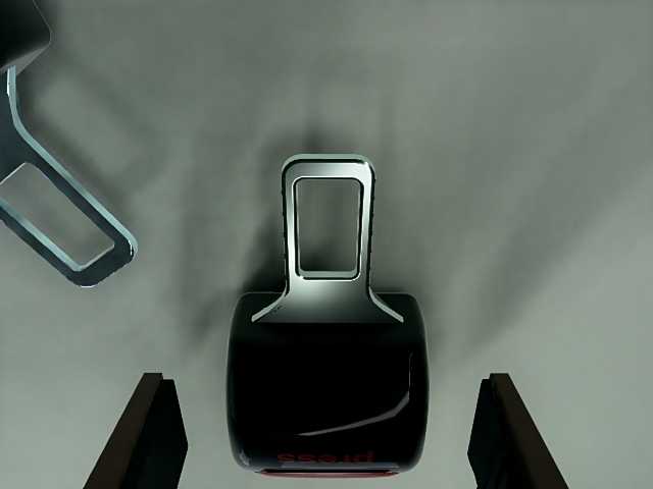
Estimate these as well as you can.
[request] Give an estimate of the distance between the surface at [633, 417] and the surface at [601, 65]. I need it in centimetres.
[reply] 11.2 centimetres or so.
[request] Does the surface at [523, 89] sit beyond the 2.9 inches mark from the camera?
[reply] Yes.
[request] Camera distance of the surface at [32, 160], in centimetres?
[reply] 9.8 centimetres or so.
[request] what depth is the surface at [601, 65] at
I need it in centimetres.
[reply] I'd estimate 10.4 centimetres.
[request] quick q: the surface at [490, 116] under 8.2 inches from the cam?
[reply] Yes.
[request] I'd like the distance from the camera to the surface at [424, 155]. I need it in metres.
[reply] Somewhere near 0.114 metres.
